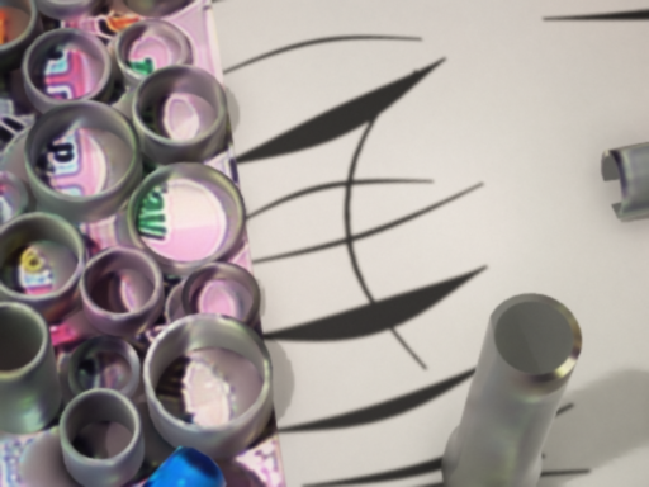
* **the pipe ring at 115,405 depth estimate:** 49 centimeters
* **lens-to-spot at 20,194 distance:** 53 centimeters
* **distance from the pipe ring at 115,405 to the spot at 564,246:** 14 centimeters
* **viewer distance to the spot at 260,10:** 56 centimeters
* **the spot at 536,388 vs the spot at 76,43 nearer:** the spot at 536,388
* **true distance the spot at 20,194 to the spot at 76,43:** 5 centimeters
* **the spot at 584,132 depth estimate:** 54 centimeters
